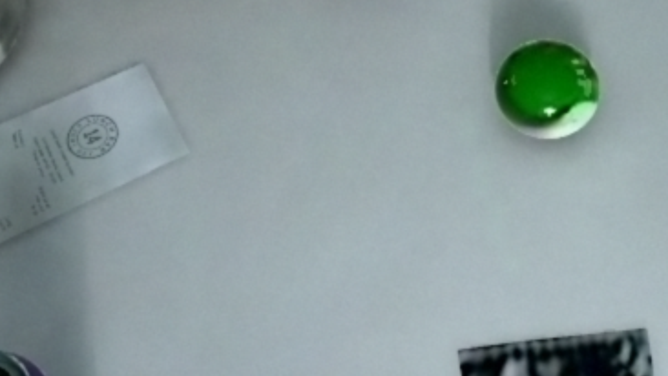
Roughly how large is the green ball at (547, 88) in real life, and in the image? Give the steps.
Physical size ≈ 6.6 cm
Endpoints: (495, 88), (600, 88)
Size in pixels = 600 - 495 = 105 px
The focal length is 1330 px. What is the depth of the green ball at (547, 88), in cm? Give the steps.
Depth = focal length · physical size / size in pixels = 1330 · 6.6 / 105 = 83.6 cm
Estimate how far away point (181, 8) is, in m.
0.936
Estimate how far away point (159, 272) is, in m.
0.819
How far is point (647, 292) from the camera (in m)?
0.798
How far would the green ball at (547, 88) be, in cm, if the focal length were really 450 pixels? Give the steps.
Depth = focal length · physical size / size in pixels = 450 · 6.6 / 105 = 28.3 cm
